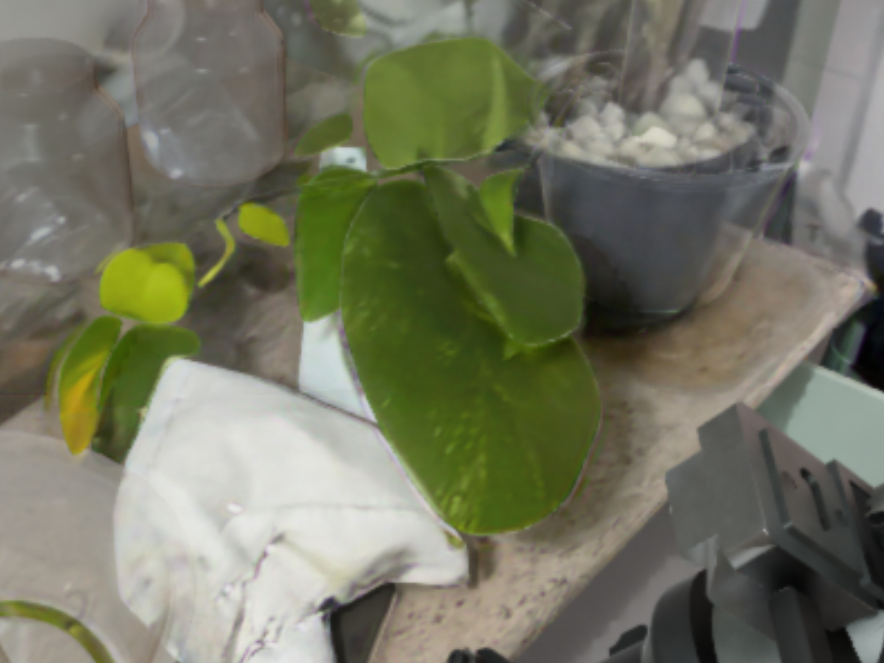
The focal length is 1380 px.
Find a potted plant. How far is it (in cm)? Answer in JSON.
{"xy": [637, 170], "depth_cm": 77.3}
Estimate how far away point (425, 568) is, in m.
0.665
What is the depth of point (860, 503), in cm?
32.2
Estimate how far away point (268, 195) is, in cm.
77.8
